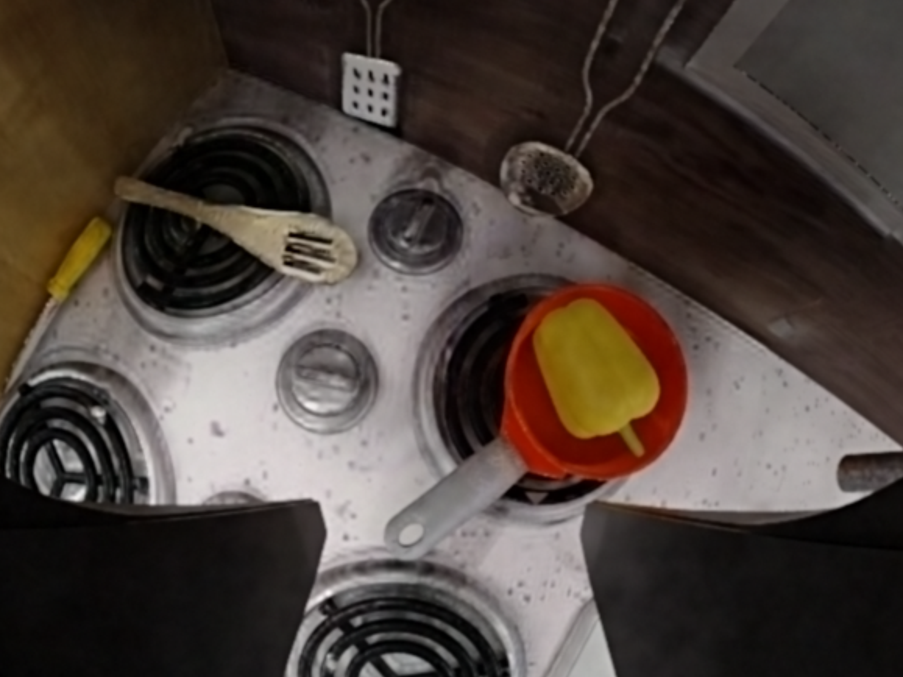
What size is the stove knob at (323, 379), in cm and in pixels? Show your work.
Actual span ≈ 3.5 cm
Endpoints: (300, 355), (350, 406)
Span in the image = √((350 − 300)² + (406 − 355)²) = 71 px
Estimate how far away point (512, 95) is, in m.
0.22
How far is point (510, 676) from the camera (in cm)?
20.7
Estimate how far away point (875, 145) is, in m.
0.13
